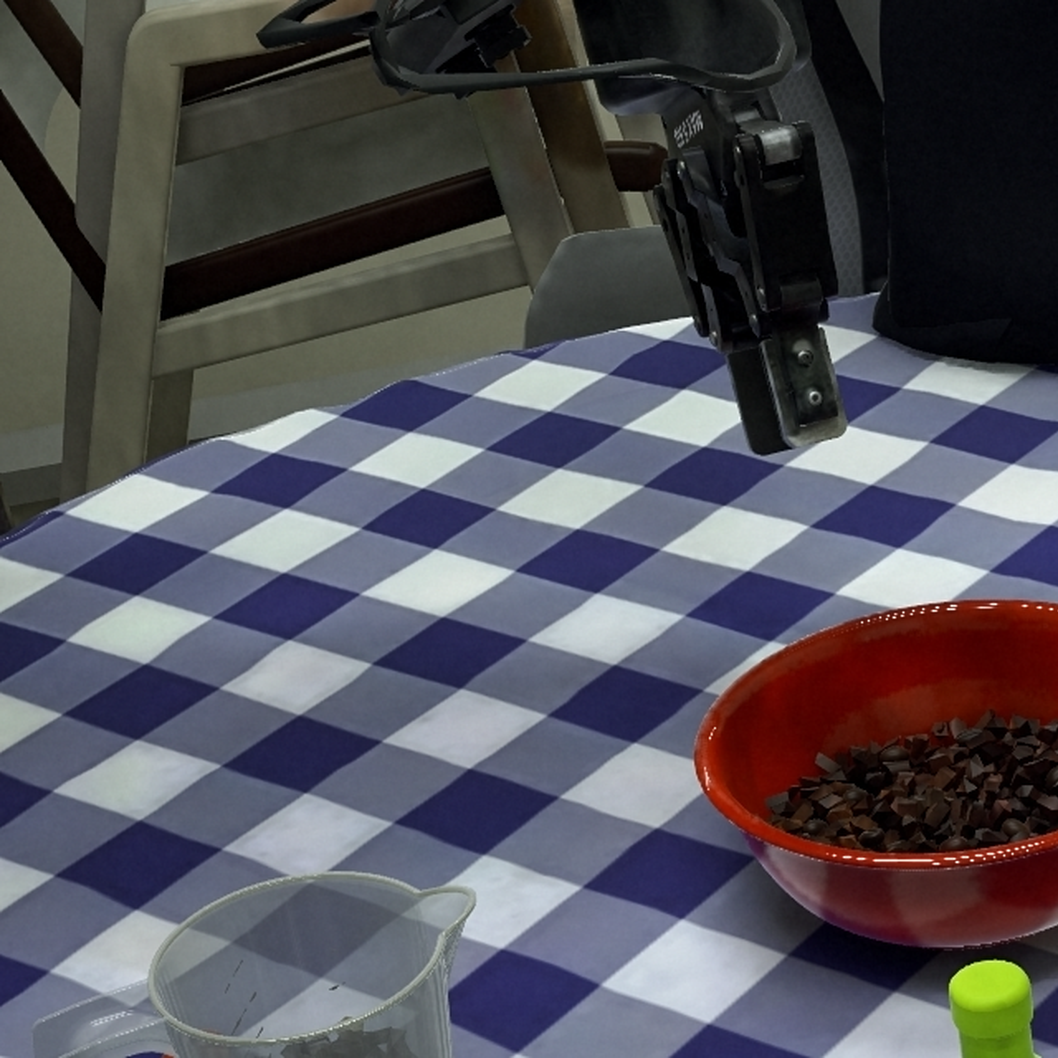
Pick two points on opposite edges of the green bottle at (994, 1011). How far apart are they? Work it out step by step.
Actual size ≈ 2.0 cm
Edge pixels: (952, 1017), (1033, 1006)
Apparent size = √((1033 − 952)² + (1017 − 1006)²) = 82 px
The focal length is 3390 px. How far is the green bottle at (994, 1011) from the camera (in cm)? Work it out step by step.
Depth = focal length × actual size ÷ apparent size = 3390 × 2.0 ÷ 82 = 82.7 cm
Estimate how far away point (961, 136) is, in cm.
142.4
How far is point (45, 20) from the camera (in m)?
2.563
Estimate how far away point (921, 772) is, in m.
1.126
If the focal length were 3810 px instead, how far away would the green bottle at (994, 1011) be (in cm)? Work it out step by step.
Depth = focal length × actual size ÷ apparent size = 3810 × 2.0 ÷ 82 = 92.9 cm
